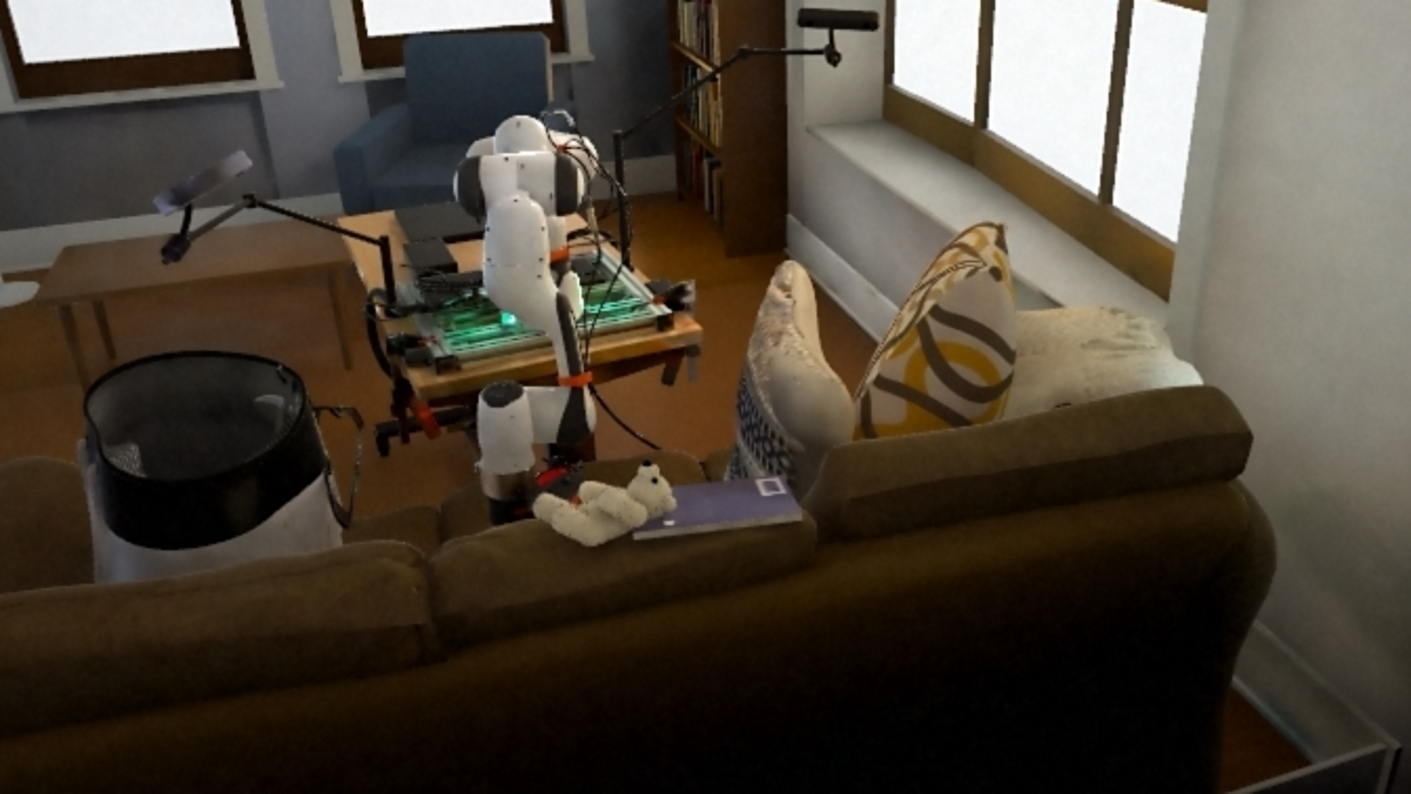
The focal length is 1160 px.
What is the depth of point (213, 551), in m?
1.630
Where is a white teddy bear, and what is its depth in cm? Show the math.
Location: (591, 519)
Opposite edges: (552, 525), (669, 486)
Apparent size = √((669 − 552)² + (525 − 486)²) = 123 px
Actual size ≈ 17.0 cm
Depth = focal length × actual size / apparent size = 1160 × 17.0 / 123 = 160.3 cm
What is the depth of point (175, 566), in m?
1.634
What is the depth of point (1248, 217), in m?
2.265
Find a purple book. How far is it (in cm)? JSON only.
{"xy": [700, 515], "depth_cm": 157.6}
